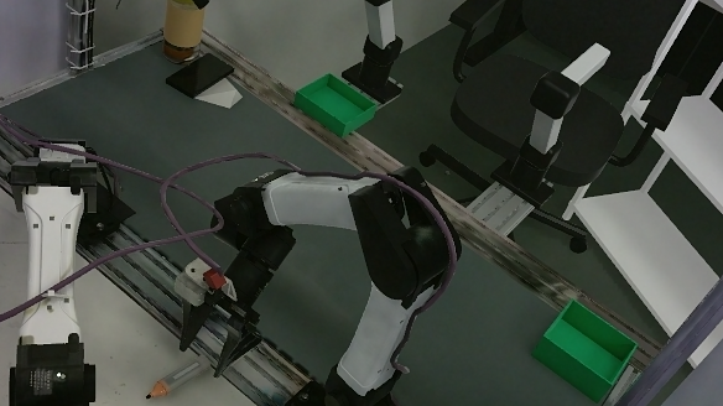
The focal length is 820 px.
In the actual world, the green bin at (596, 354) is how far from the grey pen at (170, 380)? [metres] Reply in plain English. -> Approximately 0.71 metres.
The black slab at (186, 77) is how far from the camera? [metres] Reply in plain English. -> I'd estimate 1.65 metres.
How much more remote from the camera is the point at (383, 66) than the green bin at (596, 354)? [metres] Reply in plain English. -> My estimate is 0.34 metres.
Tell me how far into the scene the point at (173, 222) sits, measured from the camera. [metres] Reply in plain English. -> Maybe 0.99 metres.
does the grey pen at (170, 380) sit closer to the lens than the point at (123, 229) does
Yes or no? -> Yes
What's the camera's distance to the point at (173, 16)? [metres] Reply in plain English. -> 1.61 metres, roughly.
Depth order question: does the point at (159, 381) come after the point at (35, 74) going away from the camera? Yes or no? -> No
